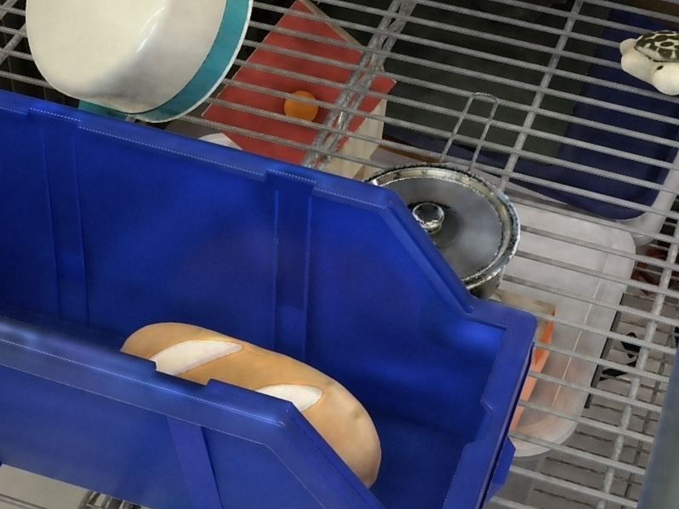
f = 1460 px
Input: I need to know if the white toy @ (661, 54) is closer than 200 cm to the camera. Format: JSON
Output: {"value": true}
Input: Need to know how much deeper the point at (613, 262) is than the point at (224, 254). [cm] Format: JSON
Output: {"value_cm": 66.0}
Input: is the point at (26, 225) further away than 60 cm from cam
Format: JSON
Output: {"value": true}
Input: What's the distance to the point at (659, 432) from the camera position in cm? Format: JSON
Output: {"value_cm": 30.0}
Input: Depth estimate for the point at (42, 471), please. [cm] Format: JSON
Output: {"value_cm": 69.8}
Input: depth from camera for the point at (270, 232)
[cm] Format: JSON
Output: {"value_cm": 68.2}
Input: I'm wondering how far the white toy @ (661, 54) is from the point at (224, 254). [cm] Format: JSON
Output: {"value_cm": 33.5}
